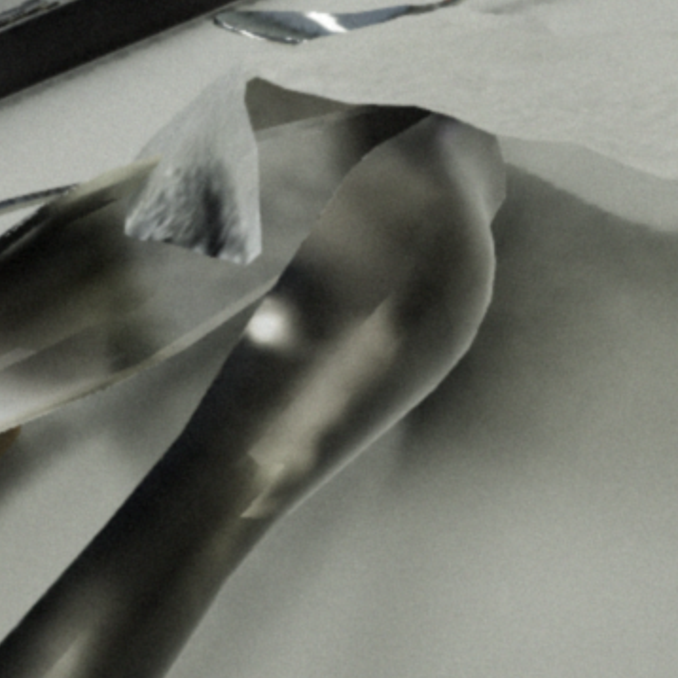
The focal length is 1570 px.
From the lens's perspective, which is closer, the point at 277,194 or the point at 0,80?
the point at 277,194

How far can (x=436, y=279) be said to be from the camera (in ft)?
0.64

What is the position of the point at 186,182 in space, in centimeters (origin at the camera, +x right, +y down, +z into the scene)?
(-2.1, -2.2, 21.7)

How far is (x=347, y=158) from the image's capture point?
10.60 inches

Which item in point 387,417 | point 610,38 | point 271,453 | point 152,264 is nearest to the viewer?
point 271,453

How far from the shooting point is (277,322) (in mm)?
175

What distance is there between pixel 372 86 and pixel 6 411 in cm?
7.0

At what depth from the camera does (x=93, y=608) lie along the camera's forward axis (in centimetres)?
13.5

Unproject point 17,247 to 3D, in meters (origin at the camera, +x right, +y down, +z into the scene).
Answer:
(-0.047, -0.013, 0.228)

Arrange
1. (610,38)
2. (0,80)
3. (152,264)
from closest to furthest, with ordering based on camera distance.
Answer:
1. (610,38)
2. (152,264)
3. (0,80)

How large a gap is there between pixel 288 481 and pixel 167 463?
0.049 feet

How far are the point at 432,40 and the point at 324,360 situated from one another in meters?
0.08

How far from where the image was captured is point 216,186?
0.20 metres

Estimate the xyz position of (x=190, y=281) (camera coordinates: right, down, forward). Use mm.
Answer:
(-24, -9, 252)

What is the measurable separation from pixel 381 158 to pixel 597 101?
0.04 m

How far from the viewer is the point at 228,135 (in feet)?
0.67

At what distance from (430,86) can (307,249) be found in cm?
2.7

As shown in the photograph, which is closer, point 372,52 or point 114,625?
point 114,625

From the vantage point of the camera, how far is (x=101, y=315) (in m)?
0.24

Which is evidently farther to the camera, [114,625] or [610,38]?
[610,38]

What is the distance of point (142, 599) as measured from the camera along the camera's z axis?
13.9cm

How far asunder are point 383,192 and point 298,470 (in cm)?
5.0

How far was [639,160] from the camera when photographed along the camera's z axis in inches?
6.58
